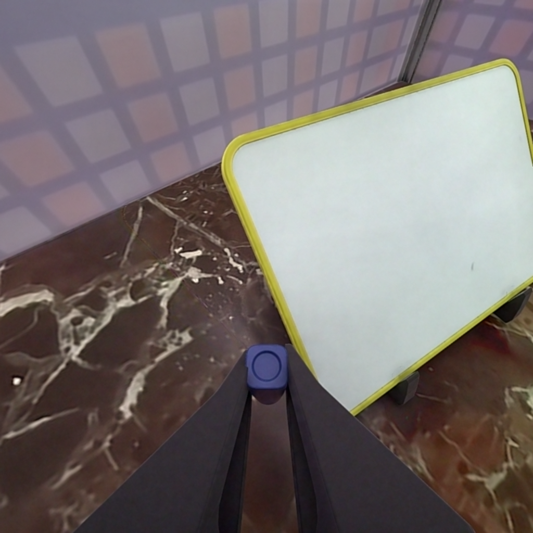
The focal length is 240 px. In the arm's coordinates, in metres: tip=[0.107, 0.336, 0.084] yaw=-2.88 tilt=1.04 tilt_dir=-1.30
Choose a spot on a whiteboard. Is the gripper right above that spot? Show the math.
Whiteboard: pixel (331, 227)
Spot straight below the gripper: (271, 398)
Gap right in the image ≈ 0.044 m
Gap up in the image ≈ 0.092 m
Image right, in the arm's axes = (cos(yaw), sin(yaw)) = (cos(-2.88), sin(-2.88)) = (-0.966, -0.259)
Image up, in the arm's axes = (-sin(yaw), cos(yaw)) = (0.259, -0.966)
Move = gap right × image right + gap up × image up = 0.044 × (-0.966, -0.259) + 0.092 × (0.259, -0.966) = (-0.019, -0.100) m
Goal = tip + move = (0.107, 0.336) + (-0.019, -0.100) = (0.088, 0.236) m
Length of the move = √((-0.019)² + (-0.100)²) = 0.102 m
Lined up (within 0.02 m)? 0.102 ≥ 0.02, so no
